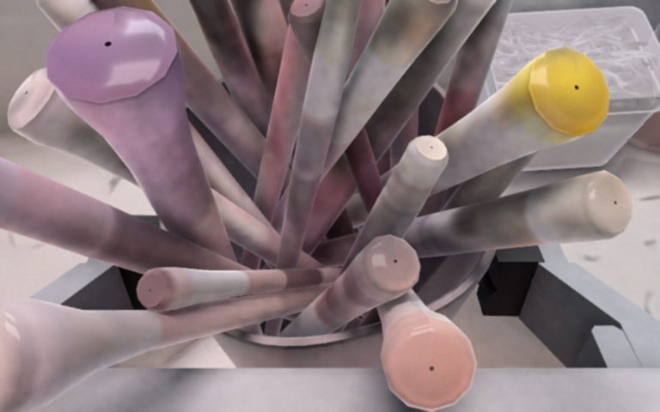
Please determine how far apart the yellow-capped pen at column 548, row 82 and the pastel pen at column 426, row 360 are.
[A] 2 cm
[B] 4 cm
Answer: B
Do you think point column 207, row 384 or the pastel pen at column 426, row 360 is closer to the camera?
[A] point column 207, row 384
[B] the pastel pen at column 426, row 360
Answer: B
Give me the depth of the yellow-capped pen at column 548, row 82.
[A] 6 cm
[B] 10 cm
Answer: A
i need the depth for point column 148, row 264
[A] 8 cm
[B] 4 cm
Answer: A
